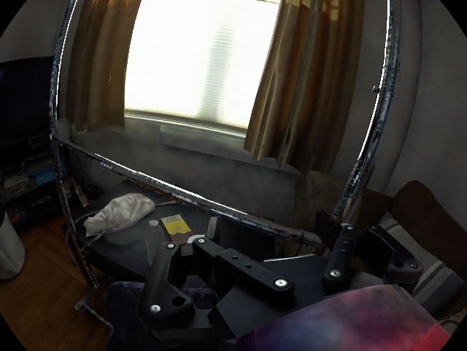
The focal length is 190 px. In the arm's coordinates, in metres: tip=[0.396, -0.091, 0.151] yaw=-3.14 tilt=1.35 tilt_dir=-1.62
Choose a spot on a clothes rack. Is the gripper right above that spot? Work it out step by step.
Clothes rack: pixel (252, 221)
Going straight down, the gripper lands at: (239, 285)
Offset right in the picture ≈ 0.006 m
Offset up in the picture ≈ 0.057 m
Picture right, in the arm's axes = (cos(yaw), sin(yaw)) = (cos(-3.14), sin(-3.14)) = (-1.000, -0.002)
Picture up, in the arm's axes = (-sin(yaw), cos(yaw)) = (0.002, -1.000)
Move = offset right × picture right + offset up × picture up = 0.006 × (-1.000, -0.002) + 0.057 × (0.002, -1.000) = (-0.006, -0.057) m
Goal = tip + move = (0.396, -0.091) + (-0.006, -0.057) = (0.390, -0.148) m
Distance to move = √((-0.006)² + (-0.057)²) = 0.057 m
Lined up (within 0.02 m)? 0.057 ≥ 0.02, so no
